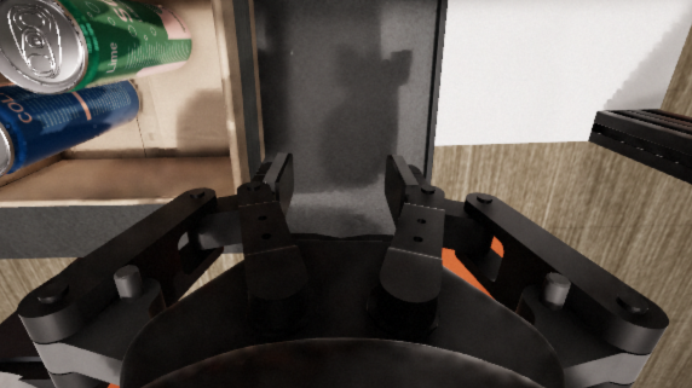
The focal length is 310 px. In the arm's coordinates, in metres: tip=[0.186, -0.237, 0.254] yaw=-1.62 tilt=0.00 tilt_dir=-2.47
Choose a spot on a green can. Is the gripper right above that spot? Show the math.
Green can: pixel (10, 19)
Spot straight below the gripper: (338, 107)
Error right in the picture ≈ -0.164 m
Error up in the picture ≈ 0.069 m
Picture right, in the arm's axes = (cos(yaw), sin(yaw)) = (cos(-1.62), sin(-1.62)) = (-0.049, -0.999)
Picture up, in the arm's axes = (-sin(yaw), cos(yaw)) = (0.999, -0.049)
Move = error right × picture right + error up × picture up = -0.164 × (-0.049, -0.999) + 0.069 × (0.999, -0.049) = (0.077, 0.160) m
Goal = tip + move = (0.186, -0.237) + (0.077, 0.160) = (0.263, -0.077) m
Length of the move = √(0.077² + 0.160²) = 0.178 m
Lined up (within 0.02 m)? 0.178 ≥ 0.02, so no
